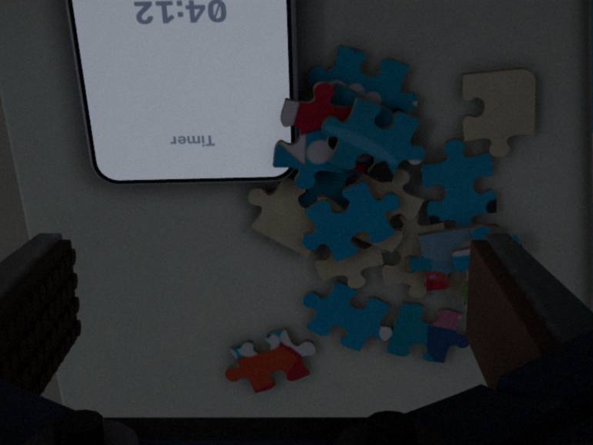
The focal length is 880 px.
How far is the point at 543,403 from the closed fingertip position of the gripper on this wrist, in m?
0.097

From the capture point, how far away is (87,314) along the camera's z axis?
38.5 centimetres

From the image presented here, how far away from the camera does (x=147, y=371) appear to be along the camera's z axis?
400 mm

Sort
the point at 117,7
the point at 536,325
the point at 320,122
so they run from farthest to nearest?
1. the point at 320,122
2. the point at 117,7
3. the point at 536,325

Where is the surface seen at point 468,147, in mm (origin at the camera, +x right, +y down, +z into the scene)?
(68, -29, 346)

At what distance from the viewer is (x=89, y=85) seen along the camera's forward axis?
1.060 ft

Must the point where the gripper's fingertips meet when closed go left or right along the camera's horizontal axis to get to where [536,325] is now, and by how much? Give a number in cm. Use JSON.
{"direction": "right", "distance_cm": 3.8}

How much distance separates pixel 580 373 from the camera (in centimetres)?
9.7

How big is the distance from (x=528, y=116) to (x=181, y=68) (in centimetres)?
13.3

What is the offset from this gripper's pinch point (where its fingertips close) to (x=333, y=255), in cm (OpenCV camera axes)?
(2.0, 0.4, 18.4)

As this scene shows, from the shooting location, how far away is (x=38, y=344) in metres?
0.148

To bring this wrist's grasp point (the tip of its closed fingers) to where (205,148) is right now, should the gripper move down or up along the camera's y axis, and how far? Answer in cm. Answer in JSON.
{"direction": "up", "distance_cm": 3.7}

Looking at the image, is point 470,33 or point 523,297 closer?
point 523,297

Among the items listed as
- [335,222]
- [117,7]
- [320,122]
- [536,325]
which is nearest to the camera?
[536,325]

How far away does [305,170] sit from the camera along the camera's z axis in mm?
338

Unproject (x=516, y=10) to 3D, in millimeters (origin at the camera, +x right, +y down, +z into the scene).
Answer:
(81, -77, 320)

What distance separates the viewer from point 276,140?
0.333m

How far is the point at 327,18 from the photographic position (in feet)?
1.054

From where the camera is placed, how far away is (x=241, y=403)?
1.341ft

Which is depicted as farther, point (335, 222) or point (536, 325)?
point (335, 222)

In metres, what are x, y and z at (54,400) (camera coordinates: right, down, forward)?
(-0.131, 0.097, 0.478)

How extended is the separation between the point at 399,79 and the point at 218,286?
4.68 inches

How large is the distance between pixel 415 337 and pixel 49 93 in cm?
18.4

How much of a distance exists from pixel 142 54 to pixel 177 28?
16mm

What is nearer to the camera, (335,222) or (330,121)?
(330,121)

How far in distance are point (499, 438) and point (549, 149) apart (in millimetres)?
279

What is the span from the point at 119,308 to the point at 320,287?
88mm
